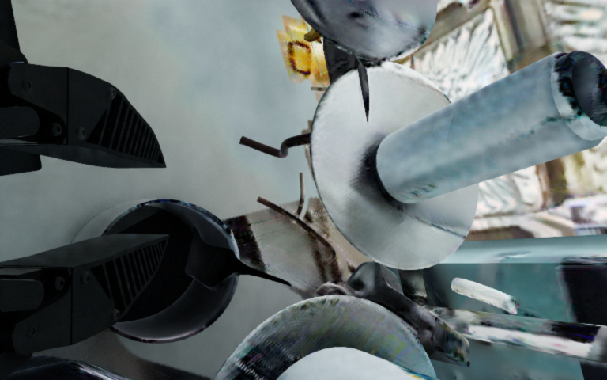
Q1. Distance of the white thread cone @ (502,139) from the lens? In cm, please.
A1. About 15.9 centimetres.

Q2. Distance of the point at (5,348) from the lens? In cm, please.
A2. About 9.8 centimetres.

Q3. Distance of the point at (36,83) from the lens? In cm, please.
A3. About 10.6 centimetres.

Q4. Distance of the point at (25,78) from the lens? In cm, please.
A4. About 10.2 centimetres.

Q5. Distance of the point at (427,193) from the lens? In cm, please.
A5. About 20.9 centimetres.

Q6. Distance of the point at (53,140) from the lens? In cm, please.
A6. About 11.6 centimetres.

